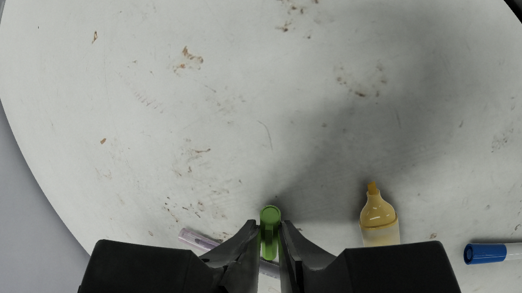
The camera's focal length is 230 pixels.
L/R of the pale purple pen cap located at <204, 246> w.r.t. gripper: left
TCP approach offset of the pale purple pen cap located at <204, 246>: 5 millimetres
